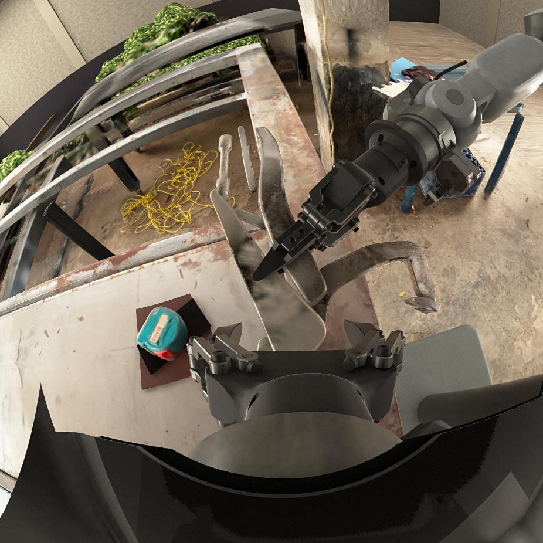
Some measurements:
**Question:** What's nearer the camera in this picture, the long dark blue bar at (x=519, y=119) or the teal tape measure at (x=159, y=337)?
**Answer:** teal tape measure

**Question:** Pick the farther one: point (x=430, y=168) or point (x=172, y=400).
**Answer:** point (x=172, y=400)

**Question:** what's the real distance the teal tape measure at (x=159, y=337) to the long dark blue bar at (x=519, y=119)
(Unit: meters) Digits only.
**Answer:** 1.711

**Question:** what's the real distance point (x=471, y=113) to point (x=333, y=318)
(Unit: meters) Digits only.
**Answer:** 0.295

